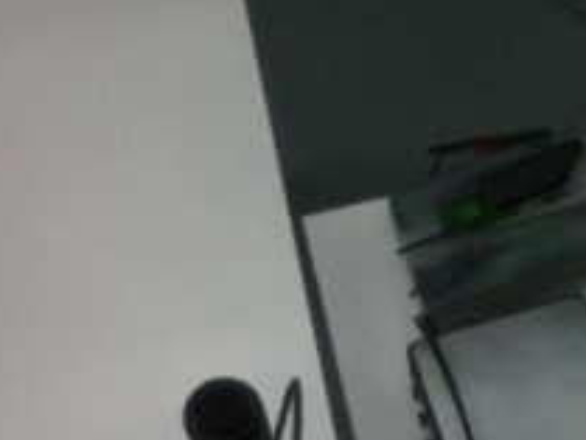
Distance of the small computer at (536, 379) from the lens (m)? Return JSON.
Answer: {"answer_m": 1.75}
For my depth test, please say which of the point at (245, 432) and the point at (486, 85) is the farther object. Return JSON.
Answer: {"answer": "point at (486, 85)"}
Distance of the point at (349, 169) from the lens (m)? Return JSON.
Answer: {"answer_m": 2.69}
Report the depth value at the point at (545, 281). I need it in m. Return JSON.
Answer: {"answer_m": 1.82}
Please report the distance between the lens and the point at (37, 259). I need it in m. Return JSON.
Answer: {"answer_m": 1.85}
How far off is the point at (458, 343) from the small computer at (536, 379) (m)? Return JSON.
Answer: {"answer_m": 0.07}
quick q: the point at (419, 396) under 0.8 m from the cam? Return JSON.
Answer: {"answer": false}
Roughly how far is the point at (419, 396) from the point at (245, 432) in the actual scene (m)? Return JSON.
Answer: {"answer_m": 0.75}
